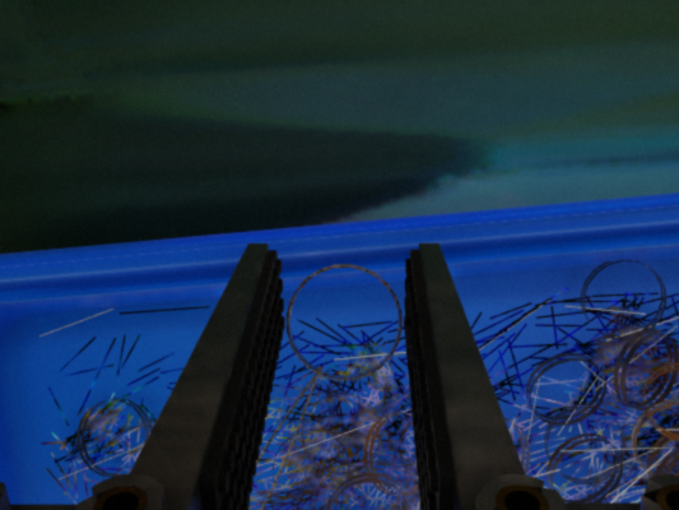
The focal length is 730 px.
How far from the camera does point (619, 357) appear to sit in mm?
222

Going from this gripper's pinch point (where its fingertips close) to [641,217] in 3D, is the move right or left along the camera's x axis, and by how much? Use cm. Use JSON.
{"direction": "right", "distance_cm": 8.1}

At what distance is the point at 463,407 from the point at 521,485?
0.022m

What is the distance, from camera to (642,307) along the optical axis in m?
0.232

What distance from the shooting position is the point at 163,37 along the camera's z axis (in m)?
0.243

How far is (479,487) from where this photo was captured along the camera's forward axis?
3.57 inches

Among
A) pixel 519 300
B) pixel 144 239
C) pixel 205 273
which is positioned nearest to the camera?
pixel 205 273

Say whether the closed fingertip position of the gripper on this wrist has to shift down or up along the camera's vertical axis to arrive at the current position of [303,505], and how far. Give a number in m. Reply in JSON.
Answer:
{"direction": "down", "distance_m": 0.078}

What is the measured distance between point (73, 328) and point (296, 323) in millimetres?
75

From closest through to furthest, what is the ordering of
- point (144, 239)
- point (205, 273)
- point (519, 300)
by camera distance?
point (205, 273) → point (519, 300) → point (144, 239)

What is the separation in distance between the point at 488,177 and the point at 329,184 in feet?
0.177

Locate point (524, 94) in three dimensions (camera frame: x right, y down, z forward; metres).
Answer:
(0.061, -0.053, 0.238)

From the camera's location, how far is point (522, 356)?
0.238 metres

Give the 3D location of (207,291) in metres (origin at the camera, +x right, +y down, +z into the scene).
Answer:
(-0.040, 0.011, 0.223)

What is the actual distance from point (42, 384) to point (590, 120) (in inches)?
8.06

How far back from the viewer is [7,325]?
0.243 meters

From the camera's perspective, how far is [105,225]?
255 mm

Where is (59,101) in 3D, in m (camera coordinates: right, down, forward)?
(-0.094, -0.052, 0.249)

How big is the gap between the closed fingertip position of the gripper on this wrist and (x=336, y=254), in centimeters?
4.1

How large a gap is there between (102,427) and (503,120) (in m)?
0.171

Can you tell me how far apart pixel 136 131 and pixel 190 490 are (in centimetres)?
17.9

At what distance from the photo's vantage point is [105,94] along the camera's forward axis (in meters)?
0.247

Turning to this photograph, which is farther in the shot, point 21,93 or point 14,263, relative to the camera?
point 21,93

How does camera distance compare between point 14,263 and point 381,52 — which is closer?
point 14,263

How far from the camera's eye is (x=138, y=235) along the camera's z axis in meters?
0.255

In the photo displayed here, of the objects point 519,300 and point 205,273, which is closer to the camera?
point 205,273

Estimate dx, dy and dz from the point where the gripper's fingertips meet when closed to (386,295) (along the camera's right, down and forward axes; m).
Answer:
(0.014, 0.005, 0.075)
